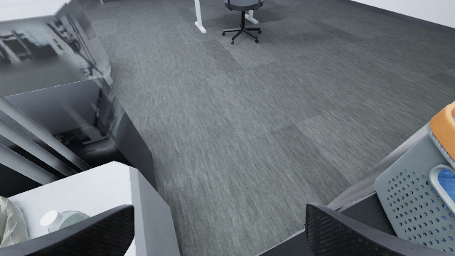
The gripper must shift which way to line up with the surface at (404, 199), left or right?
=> right
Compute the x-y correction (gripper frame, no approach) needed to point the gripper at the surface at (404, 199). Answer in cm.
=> right 28.6cm, then down 6.9cm
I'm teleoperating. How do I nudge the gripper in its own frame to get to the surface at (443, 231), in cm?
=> right 28.1cm, then down 8.6cm, then forward 11.5cm
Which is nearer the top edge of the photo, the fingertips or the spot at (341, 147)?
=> the spot at (341, 147)
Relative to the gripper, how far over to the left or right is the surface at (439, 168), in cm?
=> right 27.6cm
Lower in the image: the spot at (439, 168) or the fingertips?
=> the fingertips
